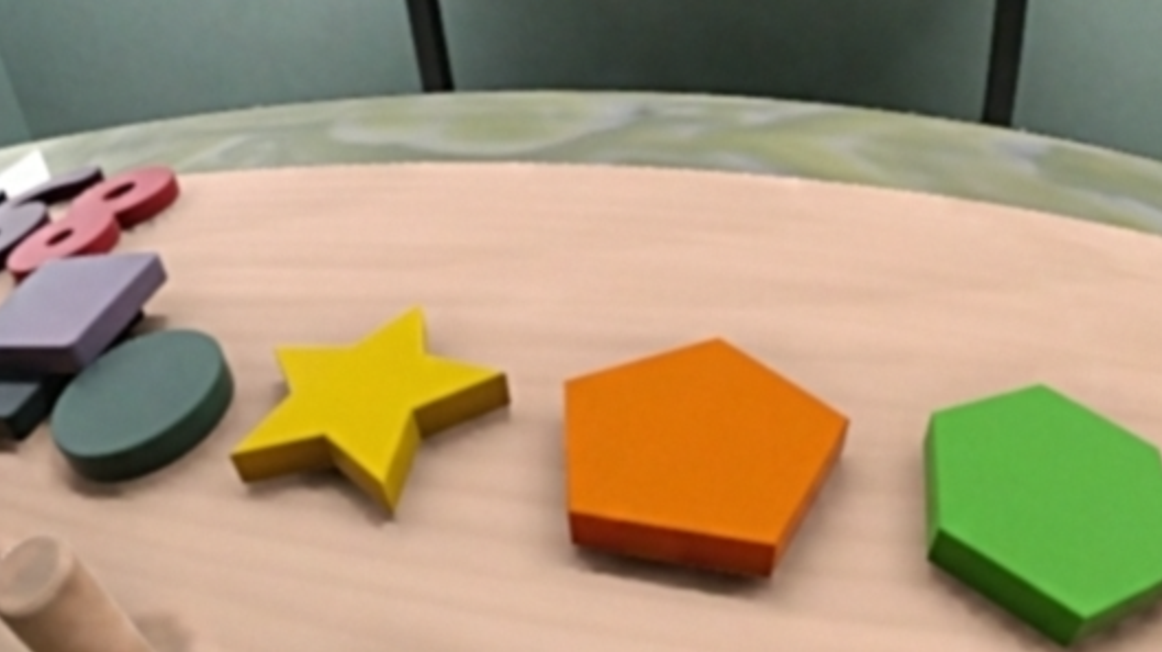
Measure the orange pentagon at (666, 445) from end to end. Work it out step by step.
Real size ≈ 3.1 cm
Edge pixels: (564, 428), (830, 472)
Size in the image = √((830 − 564)² + (472 − 428)²) = 270 px
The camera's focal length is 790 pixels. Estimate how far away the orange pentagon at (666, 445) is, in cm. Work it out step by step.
Depth = focal length × real size ÷ size in the image = 790 × 3.1 ÷ 270 = 9.1 cm
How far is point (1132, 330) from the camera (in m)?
0.102
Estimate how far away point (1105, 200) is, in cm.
15.3
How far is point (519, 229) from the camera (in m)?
0.144
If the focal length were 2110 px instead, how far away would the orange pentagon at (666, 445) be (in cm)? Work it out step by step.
Depth = focal length × real size ÷ size in the image = 2110 × 3.1 ÷ 270 = 24.2 cm
